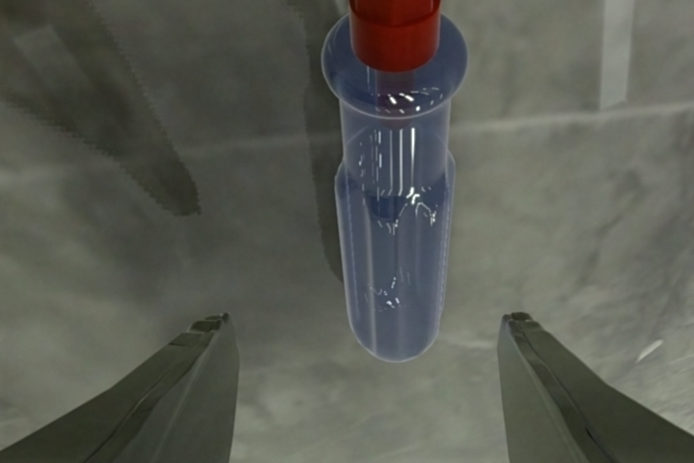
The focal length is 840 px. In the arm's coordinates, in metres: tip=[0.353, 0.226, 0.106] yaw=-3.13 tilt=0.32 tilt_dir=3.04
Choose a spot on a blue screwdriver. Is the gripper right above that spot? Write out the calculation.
Blue screwdriver: pixel (380, 89)
Where the gripper would land: (319, 192)
Offset right in the picture ≈ 0.007 m
Offset up in the picture ≈ 0.040 m
Picture right, in the arm's axes = (cos(yaw), sin(yaw)) = (cos(-3.13), sin(-3.13)) = (-1.000, -0.012)
Picture up, in the arm's axes = (-sin(yaw), cos(yaw)) = (0.012, -1.000)
Move = offset right × picture right + offset up × picture up = 0.007 × (-1.000, -0.012) + 0.040 × (0.012, -1.000) = (-0.007, -0.040) m
New position = tip + move = (0.353, 0.226) + (-0.007, -0.040) = (0.346, 0.186) m
Length of the move = √((-0.007)² + (-0.040)²) = 0.041 m
Lined up (within 0.02 m)? 0.041 ≥ 0.02, so no
